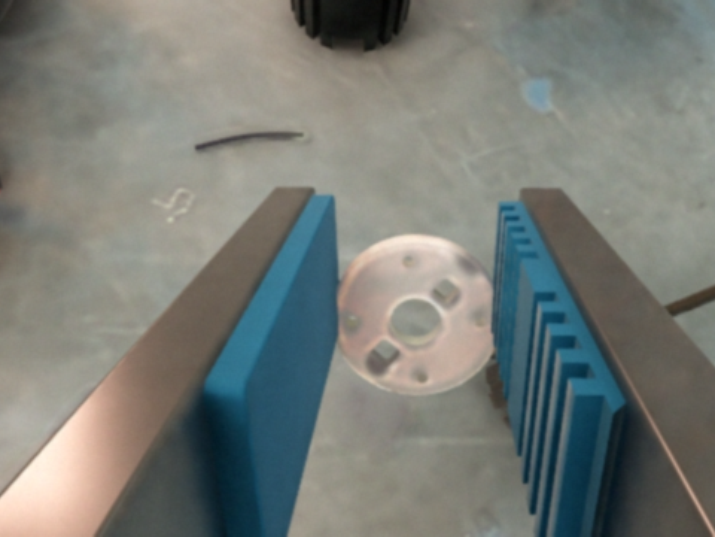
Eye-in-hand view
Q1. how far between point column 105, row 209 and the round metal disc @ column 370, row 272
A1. 16.3 centimetres

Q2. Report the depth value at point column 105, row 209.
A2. 21.6 centimetres

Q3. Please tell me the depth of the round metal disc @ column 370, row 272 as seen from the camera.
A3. 8.4 centimetres

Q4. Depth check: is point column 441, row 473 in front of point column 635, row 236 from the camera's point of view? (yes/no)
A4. Yes

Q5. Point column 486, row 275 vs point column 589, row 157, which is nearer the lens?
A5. Point column 486, row 275

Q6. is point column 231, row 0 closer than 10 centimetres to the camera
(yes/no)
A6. No

